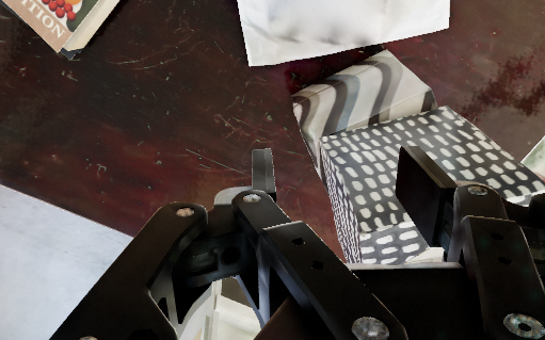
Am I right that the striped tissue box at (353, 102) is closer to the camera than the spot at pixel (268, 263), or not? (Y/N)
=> N
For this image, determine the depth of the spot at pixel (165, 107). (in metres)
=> Maybe 0.483 m.
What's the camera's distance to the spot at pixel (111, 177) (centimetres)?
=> I'd say 52.1 cm.
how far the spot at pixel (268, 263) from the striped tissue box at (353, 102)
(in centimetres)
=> That's roughly 31.3 cm.
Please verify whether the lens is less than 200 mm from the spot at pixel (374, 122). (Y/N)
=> N
